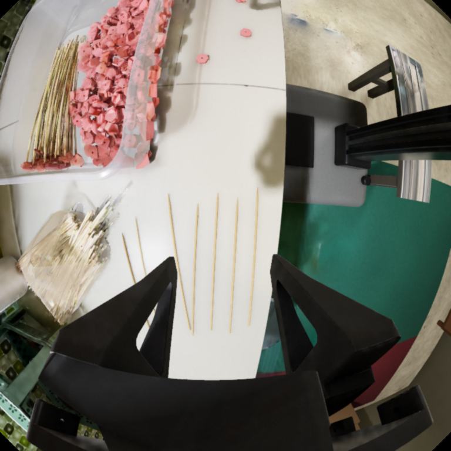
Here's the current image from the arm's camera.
[request] What's the spacing between the jaw tips and pixel (229, 269)?
1) 448 mm
2) 256 mm
3) 146 mm
4) 783 mm
[reply] 3)
[request] Tell me how far the end effector's fingertips are from pixel (184, 141).
1) 54 mm
2) 94 mm
3) 164 mm
[reply] 3)
[request] to point at pixel (123, 179) how must the gripper move in left right and up down
1) left 118 mm, up 6 mm
2) right 118 mm, up 6 mm
[reply] 1)
[request] Along the approach vector, what's the offset from the TCP to pixel (123, 179)?
1) 140 mm
2) 67 mm
3) 32 mm
4) 16 mm
[reply] 1)
